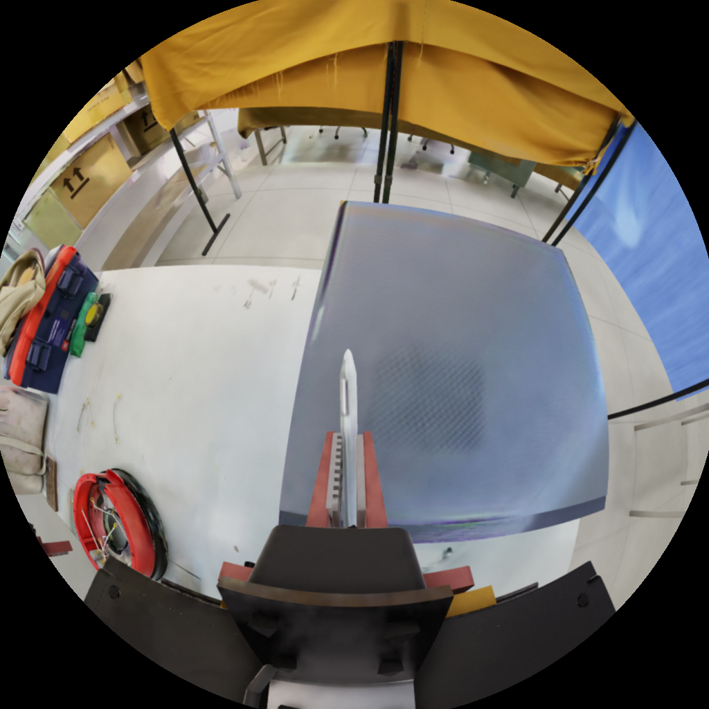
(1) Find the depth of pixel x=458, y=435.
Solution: 7.5 inches
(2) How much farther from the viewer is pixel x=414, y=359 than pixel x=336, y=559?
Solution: 7.4 inches
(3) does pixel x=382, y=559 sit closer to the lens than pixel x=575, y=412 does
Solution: Yep
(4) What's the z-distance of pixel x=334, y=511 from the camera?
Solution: 2.9 inches
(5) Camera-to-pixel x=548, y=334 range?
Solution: 8.9 inches
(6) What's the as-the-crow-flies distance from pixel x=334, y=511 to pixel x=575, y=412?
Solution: 10.6 inches
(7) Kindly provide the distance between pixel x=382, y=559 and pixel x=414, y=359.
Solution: 7.7 inches
